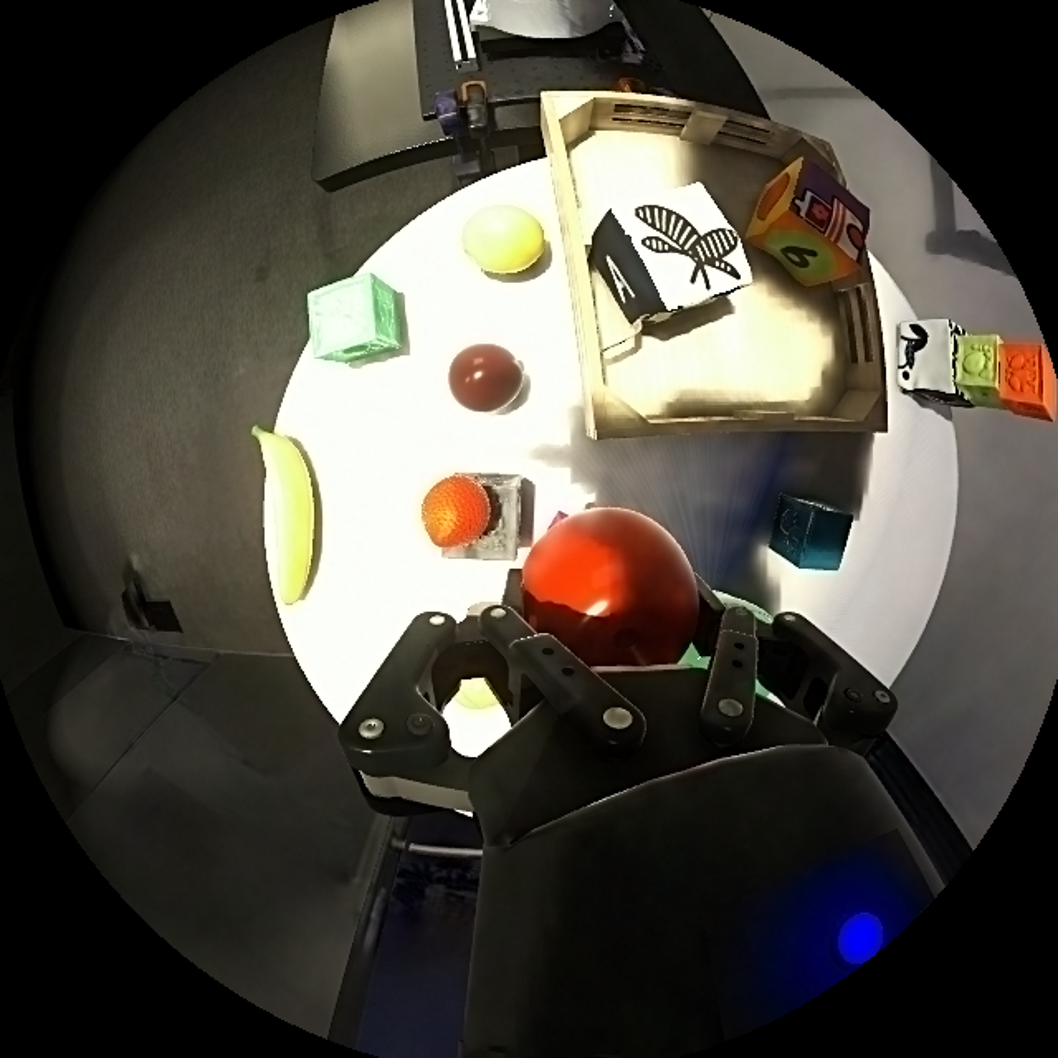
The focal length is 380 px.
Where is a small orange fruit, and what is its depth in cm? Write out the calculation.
Location: (445, 506)
Endpoints: (421, 522), (489, 500)
Span in pixels = sqrt((489 - 421)^2 + (522 - 500)^2) = 71 px
True span: about 4.3 cm
Depth = focal length * true span / span in pixels = 380 * 4.3 / 71 = 23.0 cm
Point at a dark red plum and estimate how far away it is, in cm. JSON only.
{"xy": [493, 377], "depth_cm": 23.5}
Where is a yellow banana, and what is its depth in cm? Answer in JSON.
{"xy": [296, 516], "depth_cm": 28.5}
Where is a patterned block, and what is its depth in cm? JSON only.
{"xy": [919, 359], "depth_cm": 21.1}
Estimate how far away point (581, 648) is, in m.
0.120
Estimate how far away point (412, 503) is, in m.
0.314
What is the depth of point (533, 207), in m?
0.233
